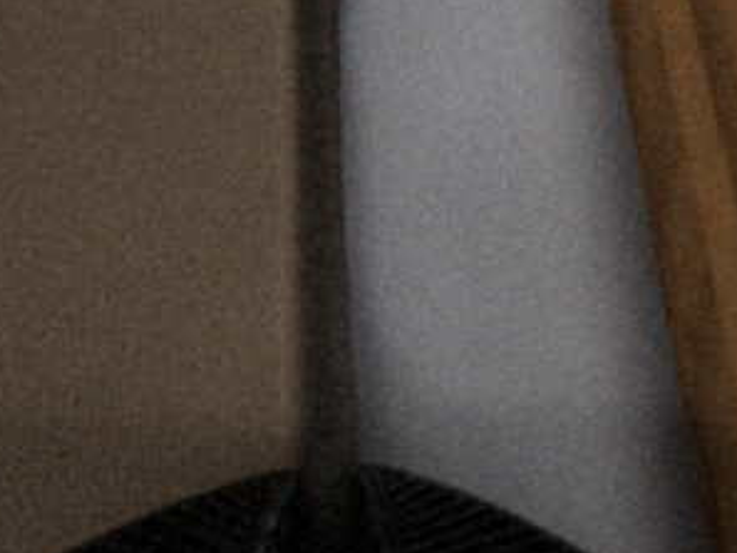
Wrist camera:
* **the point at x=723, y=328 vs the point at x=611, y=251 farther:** The point at x=611, y=251
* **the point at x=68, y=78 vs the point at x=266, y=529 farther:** The point at x=68, y=78
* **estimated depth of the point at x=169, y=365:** 16.3 cm
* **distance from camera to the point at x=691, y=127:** 16.3 cm
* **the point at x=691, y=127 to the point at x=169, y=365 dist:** 12.0 cm
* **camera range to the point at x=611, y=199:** 18.5 cm
